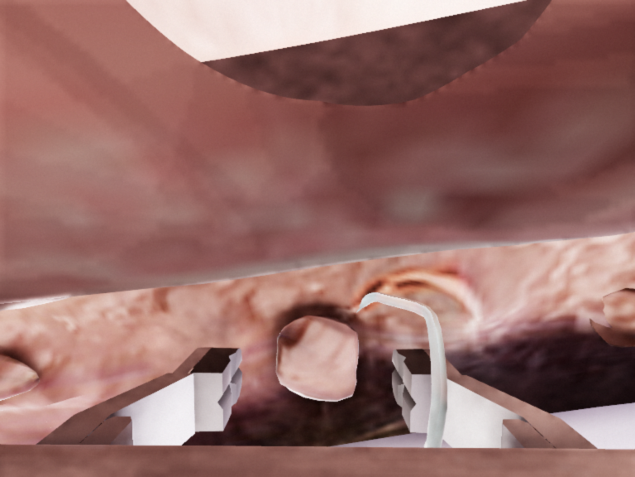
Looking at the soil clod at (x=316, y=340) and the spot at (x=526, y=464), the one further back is the soil clod at (x=316, y=340).
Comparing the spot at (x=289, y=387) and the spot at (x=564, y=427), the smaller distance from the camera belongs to the spot at (x=564, y=427).
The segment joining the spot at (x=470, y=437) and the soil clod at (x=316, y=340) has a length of 5.0 centimetres.
